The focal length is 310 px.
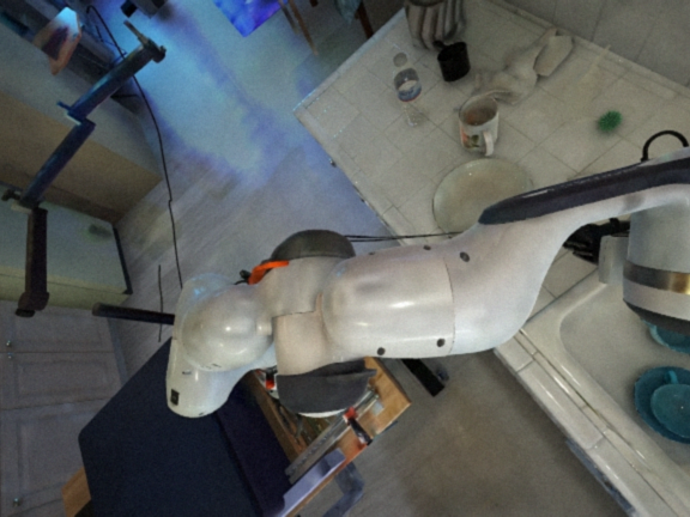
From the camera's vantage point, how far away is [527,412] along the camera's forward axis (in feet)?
4.241

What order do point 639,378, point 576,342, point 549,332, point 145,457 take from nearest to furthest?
point 549,332 < point 639,378 < point 576,342 < point 145,457

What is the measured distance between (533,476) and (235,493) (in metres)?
1.211

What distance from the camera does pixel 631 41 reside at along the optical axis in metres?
0.624

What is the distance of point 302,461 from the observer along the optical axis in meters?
0.812

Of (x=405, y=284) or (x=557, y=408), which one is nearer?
(x=405, y=284)

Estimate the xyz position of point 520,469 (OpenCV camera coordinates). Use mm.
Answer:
(735, 877, 1251)

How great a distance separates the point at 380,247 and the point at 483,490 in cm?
122.4

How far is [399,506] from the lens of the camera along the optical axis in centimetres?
139.7

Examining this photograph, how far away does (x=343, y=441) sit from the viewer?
81.3 centimetres

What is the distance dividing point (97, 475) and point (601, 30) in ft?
5.347

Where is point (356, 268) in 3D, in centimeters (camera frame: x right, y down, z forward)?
(1.2, 0.9, 27.6)

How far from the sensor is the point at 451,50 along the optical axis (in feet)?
2.675

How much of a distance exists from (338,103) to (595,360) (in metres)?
0.994

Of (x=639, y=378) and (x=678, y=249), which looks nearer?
(x=678, y=249)

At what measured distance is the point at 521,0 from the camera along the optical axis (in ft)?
2.566

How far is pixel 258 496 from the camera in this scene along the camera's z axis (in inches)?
26.56
